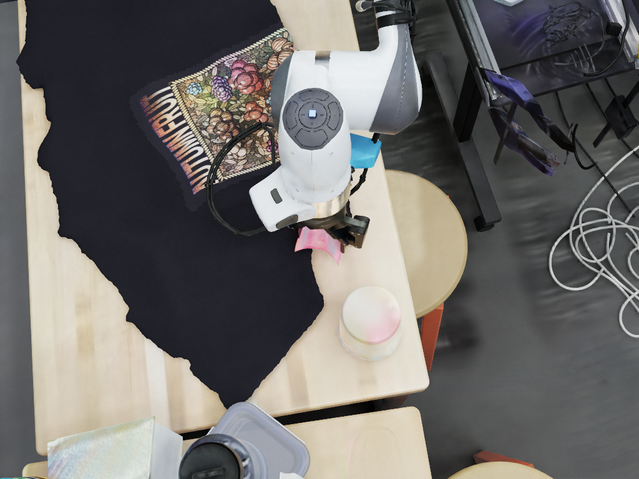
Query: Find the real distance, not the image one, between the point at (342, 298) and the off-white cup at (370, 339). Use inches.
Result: about 6.0 inches
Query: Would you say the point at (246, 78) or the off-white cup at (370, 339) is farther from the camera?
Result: the point at (246, 78)
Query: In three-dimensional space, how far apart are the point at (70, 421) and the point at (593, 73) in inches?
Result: about 42.0 inches
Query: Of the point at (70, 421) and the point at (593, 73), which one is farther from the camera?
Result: the point at (593, 73)
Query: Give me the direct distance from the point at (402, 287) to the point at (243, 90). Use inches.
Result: about 17.0 inches
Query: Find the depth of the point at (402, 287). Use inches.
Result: about 43.7 inches
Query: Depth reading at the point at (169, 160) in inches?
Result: about 46.4 inches
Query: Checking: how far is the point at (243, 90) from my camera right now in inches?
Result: about 47.9 inches
